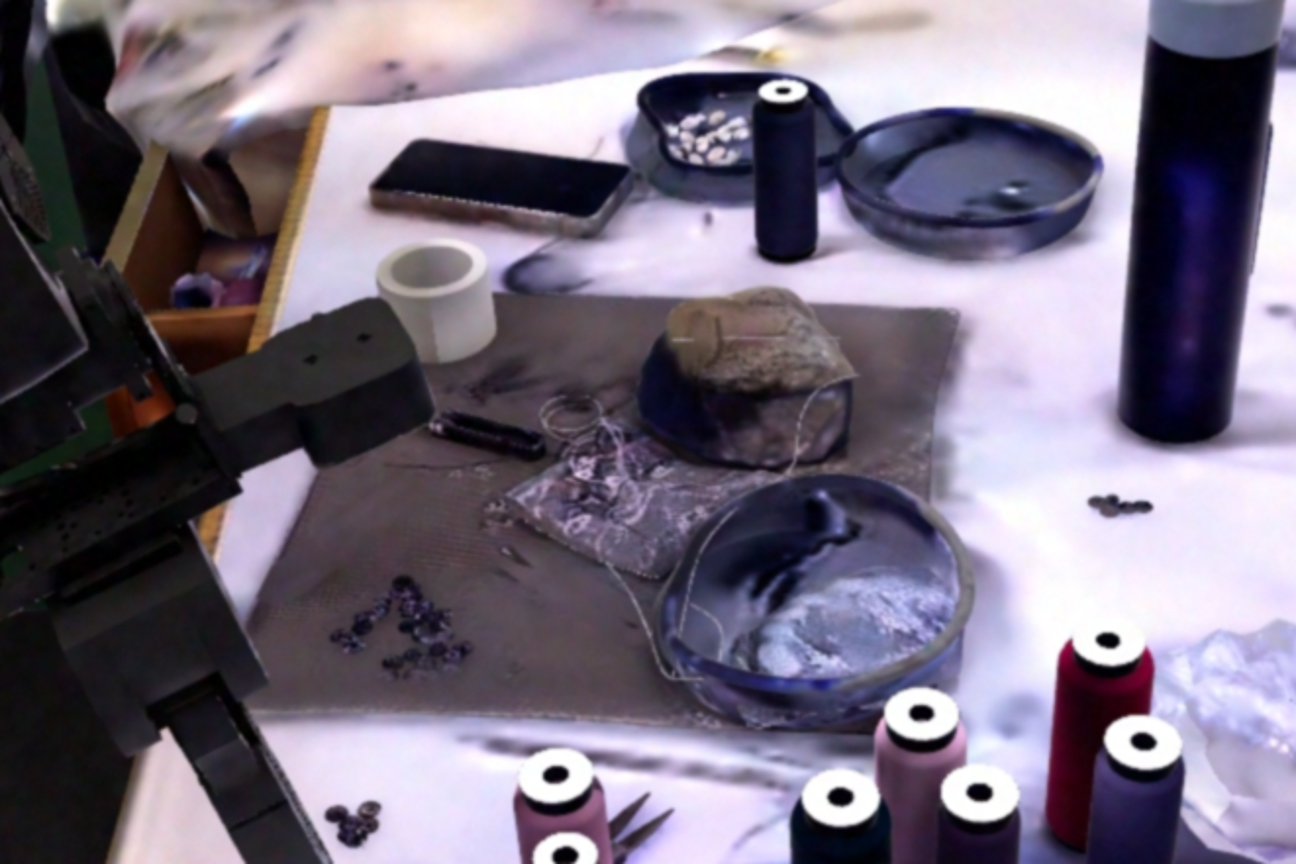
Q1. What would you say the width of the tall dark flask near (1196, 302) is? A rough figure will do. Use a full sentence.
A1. In reality, the tall dark flask near (1196, 302) is 6 cm wide.

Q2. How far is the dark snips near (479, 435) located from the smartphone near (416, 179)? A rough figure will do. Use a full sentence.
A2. Taking depth into account, the dark snips near (479, 435) and the smartphone near (416, 179) are 29 cm apart.

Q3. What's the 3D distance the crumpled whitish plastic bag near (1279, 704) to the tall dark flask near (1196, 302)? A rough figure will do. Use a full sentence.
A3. The 3D distance between the crumpled whitish plastic bag near (1279, 704) and the tall dark flask near (1196, 302) comes to 24 cm.

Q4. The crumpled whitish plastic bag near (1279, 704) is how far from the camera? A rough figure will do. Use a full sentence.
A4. In camera coordinates, the crumpled whitish plastic bag near (1279, 704) has a depth of 87 cm.

